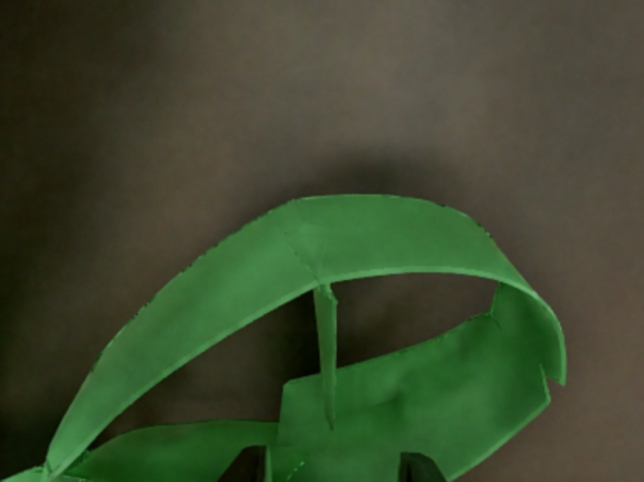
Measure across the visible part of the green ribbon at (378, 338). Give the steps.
Actual size ~ 5.9 cm
Edge pixels: (113, 338), (564, 338)
Size in pixels = 564 - 113 = 451 px
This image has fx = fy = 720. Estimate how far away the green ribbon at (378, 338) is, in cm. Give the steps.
Depth = focal length * actual size / size in pixels = 720 * 5.9 / 451 = 9.4 cm
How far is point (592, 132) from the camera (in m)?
0.109
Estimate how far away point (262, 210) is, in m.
0.122
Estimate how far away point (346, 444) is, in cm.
11.0
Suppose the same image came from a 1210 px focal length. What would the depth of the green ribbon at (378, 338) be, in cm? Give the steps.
Depth = focal length * actual size / size in pixels = 1210 * 5.9 / 451 = 15.8 cm
